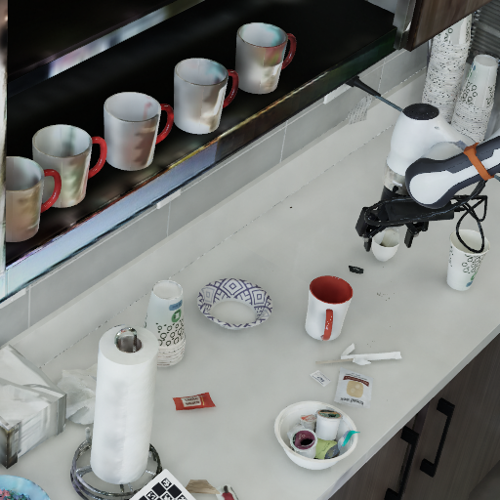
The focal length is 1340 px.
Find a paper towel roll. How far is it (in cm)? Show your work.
Pixel: (114, 396)
Edge pixels: (95, 402), (154, 406)
Span in the image = √((154 - 95)² + (406 - 402)²) = 59 px
Real span ≈ 9.8 cm
Distance = focal length · real span / span in the image = 1340 · 9.8 / 59 = 222.6 cm
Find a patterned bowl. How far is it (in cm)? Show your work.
Pixel: (235, 308)
Edge pixels: (197, 304), (272, 304)
Span in the image = 272 - 197 = 75 px
Real span ≈ 15.6 cm
Distance = focal length · real span / span in the image = 1340 · 15.6 / 75 = 278.7 cm
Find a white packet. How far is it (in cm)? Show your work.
Pixel: (349, 382)
Edge pixels: (337, 385), (372, 391)
Span in the image = √((372 - 337)² + (391 - 385)²) = 36 px
Real span ≈ 6.9 cm
Distance = focal length · real span / span in the image = 1340 · 6.9 / 36 = 256.8 cm
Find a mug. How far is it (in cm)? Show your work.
Pixel: (261, 62)
Edge pixels: (265, 23), (265, 93)
Span in the image = 93 - 23 = 70 px
Real span ≈ 11.6 cm
Distance = focal length · real span / span in the image = 1340 · 11.6 / 70 = 222.1 cm
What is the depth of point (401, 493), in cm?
282.0
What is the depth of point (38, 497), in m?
2.266
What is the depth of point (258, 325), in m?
2.757
